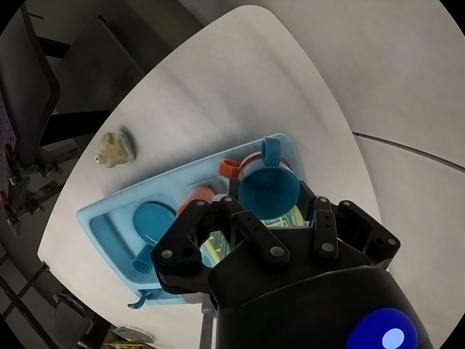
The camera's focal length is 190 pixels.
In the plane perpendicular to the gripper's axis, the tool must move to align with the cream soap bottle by 218 mm left and 9 mm up.
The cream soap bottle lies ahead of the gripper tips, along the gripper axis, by 84 mm.
